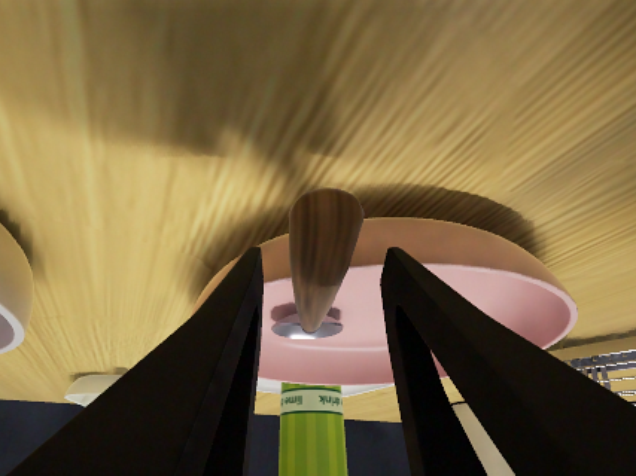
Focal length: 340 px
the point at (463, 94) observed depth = 10 cm
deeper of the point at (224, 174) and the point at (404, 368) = the point at (224, 174)
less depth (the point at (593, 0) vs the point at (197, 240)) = the point at (593, 0)
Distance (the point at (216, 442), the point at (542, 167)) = 13 cm
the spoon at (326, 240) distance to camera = 7 cm
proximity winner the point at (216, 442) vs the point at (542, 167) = the point at (216, 442)
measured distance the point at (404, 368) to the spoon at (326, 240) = 4 cm
